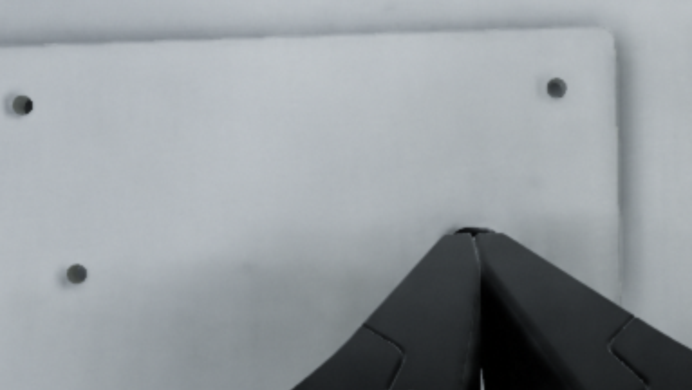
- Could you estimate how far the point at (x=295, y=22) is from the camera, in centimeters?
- Looks like 14.8 cm.
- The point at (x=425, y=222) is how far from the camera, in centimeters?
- The depth is 13.6 cm.
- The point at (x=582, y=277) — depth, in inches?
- Estimated at 5.3 in.
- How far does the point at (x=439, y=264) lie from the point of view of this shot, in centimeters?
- About 9.5 cm.
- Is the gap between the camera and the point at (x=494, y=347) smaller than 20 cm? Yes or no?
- yes
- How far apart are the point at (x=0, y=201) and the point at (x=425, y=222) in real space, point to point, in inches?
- My estimate is 2.8 in.
